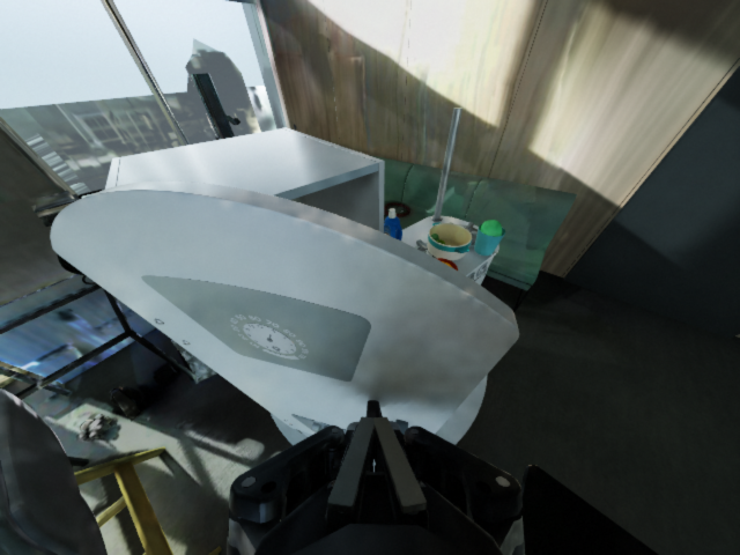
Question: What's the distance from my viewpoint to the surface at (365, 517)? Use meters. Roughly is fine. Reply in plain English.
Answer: The surface at (365, 517) lies at roughly 0.08 m from the camera.

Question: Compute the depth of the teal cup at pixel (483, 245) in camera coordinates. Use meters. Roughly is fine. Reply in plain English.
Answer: Seen from the camera, the teal cup at pixel (483, 245) lies at a depth of 0.67 m.

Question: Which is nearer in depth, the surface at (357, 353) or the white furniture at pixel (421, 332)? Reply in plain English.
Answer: Between the white furniture at pixel (421, 332) and the surface at (357, 353), the nearer to the camera turns out to be the white furniture at pixel (421, 332).

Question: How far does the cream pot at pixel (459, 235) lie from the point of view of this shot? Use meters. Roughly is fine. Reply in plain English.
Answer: Looking through the camera, the cream pot at pixel (459, 235) is about 0.69 m away.

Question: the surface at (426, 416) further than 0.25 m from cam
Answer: no

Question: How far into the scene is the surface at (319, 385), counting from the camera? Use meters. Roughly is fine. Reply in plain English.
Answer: Seen from the camera, the surface at (319, 385) lies at a depth of 0.19 m.

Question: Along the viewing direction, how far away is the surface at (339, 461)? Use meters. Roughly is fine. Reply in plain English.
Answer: Looking through the camera, the surface at (339, 461) is about 0.12 m away.

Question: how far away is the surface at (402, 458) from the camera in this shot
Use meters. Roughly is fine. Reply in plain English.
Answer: The camera's distance to the surface at (402, 458) comes out to 0.10 m.

